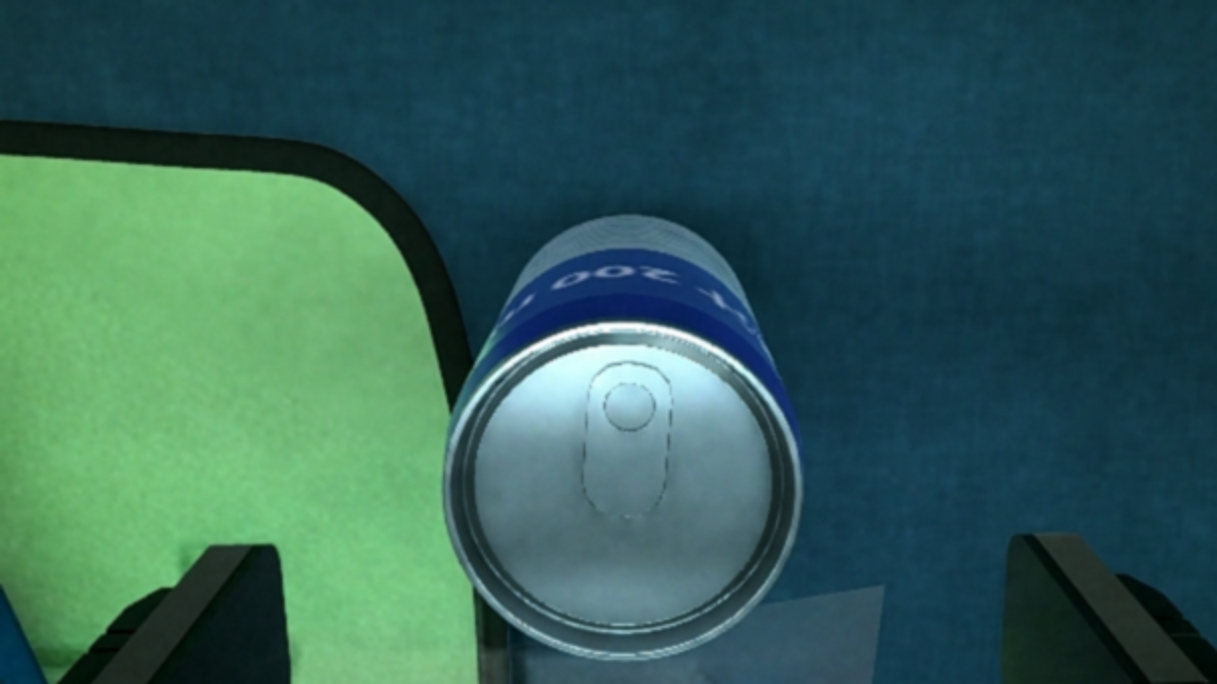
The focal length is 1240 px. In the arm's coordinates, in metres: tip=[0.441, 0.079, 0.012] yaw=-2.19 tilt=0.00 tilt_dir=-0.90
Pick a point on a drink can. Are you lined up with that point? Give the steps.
Drink can: pixel (590, 372)
Going straight down, the gripper lands at: (643, 512)
Error right in the picture ≈ -0.007 m
Error up in the picture ≈ 0.021 m
Picture right, in the arm's axes = (cos(yaw), sin(yaw)) = (cos(-2.19), sin(-2.19)) = (-0.580, -0.814)
Picture up, in the arm's axes = (-sin(yaw), cos(yaw)) = (0.814, -0.580)
Move = error right × picture right + error up × picture up = -0.007 × (-0.580, -0.814) + 0.021 × (0.814, -0.580) = (0.021, -0.006) m
Target = tip + move = (0.441, 0.079) + (0.021, -0.006) = (0.462, 0.073) m
Distance to move = √(0.021² + (-0.006)²) = 0.022 m
Lined up (within 0.02 m)? 0.022 ≥ 0.02, so no
